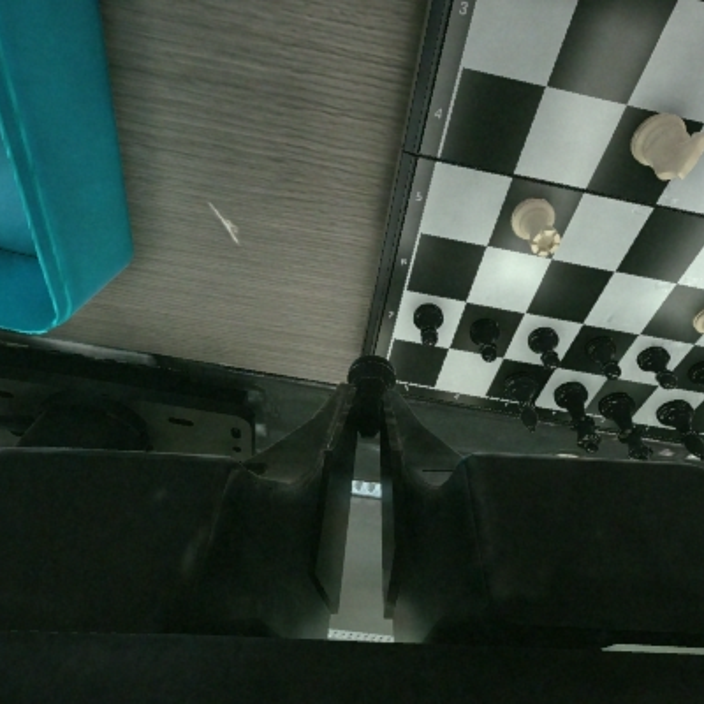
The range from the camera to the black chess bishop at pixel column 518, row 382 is 24.3 centimeters.
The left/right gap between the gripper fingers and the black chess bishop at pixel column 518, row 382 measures 8.0 centimeters to the right.
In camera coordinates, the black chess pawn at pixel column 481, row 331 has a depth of 22.0 centimeters.
